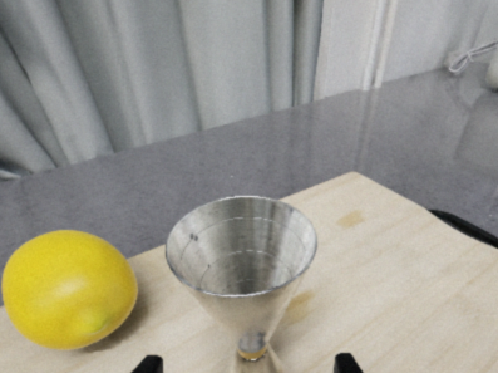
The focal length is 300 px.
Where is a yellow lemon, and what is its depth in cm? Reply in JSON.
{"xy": [40, 297], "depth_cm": 15.1}
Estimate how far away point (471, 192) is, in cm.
36.4
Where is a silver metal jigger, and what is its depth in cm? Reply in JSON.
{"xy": [272, 243], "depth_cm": 11.8}
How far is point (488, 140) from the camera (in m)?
0.485
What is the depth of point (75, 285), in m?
0.155
